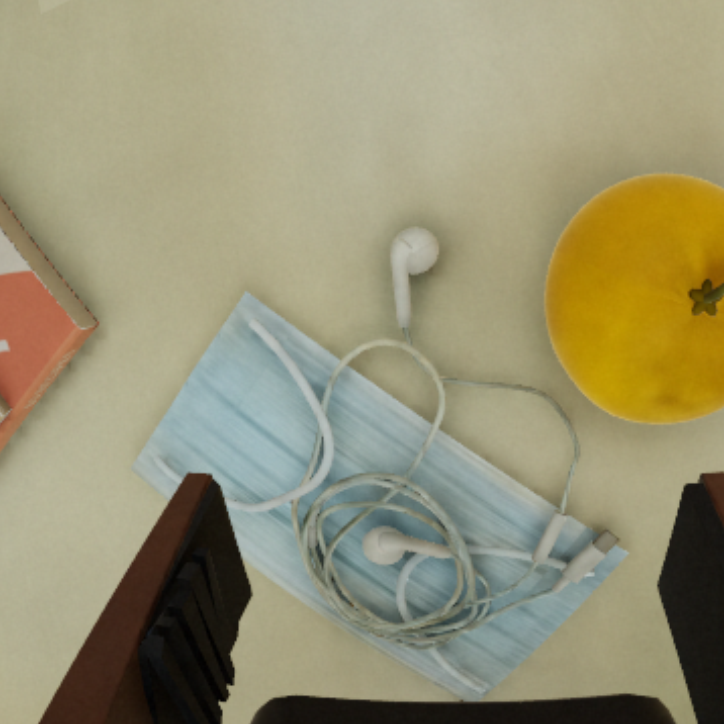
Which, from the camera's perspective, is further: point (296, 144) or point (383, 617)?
point (383, 617)

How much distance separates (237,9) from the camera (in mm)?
210

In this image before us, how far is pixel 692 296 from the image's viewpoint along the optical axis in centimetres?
15.1

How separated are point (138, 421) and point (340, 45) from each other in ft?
0.53

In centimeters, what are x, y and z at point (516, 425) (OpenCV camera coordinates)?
(5.5, 2.3, 23.2)

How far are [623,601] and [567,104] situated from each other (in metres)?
0.19

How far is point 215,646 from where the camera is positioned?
3.67 inches

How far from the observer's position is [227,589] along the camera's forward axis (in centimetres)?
10.5

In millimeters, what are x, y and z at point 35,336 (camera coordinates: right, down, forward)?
(-127, -7, 239)

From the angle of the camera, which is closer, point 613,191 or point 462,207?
point 613,191

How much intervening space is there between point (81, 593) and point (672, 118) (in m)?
0.32

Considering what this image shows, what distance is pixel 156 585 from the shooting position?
0.08 m

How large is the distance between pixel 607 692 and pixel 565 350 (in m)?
0.18

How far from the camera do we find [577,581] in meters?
0.24

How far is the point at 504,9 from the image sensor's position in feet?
0.64

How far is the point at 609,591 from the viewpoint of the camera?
0.24m

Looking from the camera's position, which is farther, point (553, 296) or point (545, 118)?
point (545, 118)
